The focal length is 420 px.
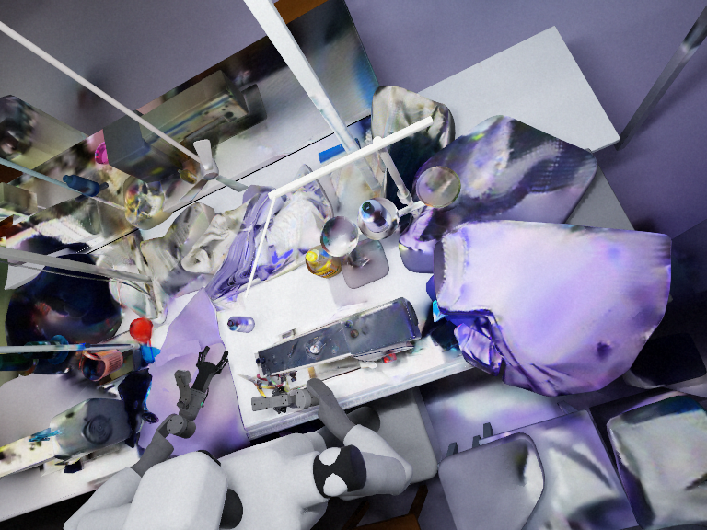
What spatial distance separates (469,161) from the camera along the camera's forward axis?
1.267 metres

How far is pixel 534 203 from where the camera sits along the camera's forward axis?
1243 mm

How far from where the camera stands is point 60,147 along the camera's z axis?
236.1 centimetres

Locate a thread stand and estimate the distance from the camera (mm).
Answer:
[428,188], 1215 mm

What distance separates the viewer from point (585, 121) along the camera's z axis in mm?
1404

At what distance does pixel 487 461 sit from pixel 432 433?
405 mm

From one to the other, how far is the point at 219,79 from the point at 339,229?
2.509 feet

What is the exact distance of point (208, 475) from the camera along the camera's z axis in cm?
75.0

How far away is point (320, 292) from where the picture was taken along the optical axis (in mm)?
1510

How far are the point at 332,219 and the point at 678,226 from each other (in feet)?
5.278

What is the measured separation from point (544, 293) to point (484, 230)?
0.782ft

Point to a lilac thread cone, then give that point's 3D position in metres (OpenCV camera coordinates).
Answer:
(375, 210), at (0.057, -0.147, 1.126)

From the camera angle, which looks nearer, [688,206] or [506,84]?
[506,84]

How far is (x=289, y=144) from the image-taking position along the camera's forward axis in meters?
1.659

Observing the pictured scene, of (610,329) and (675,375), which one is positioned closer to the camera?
(610,329)

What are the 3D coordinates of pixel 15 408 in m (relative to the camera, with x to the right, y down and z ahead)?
(-1.488, 0.628, 1.827)

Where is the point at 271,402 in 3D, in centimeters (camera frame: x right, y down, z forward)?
(-25.5, 42.4, 129.6)

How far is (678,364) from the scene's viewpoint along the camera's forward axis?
5.115 feet

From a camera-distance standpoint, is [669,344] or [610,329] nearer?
[610,329]
